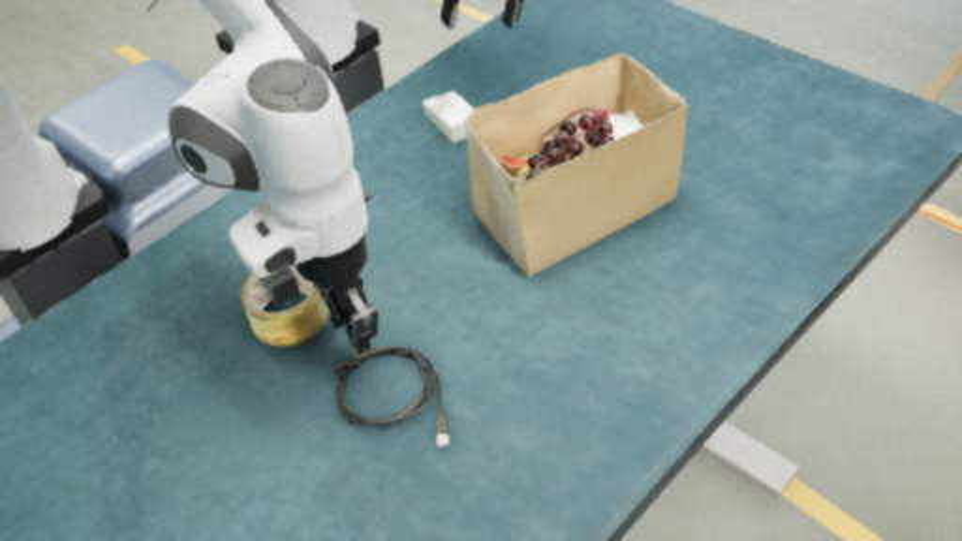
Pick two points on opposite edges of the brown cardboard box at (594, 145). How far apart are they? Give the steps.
Actual size ≈ 28.3 cm
Endpoints: (473, 206), (683, 101)
Apparent size = √((683 − 473)² + (206 − 101)²) = 235 px
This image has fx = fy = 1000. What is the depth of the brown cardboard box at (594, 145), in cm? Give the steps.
Distance = focal length × actual size / apparent size = 1000 × 28.3 / 235 = 120.4 cm
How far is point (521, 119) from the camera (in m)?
1.221
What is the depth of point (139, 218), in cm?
141.1
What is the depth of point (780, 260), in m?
1.192
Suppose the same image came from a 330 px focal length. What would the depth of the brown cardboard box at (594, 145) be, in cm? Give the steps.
Distance = focal length × actual size / apparent size = 330 × 28.3 / 235 = 39.7 cm
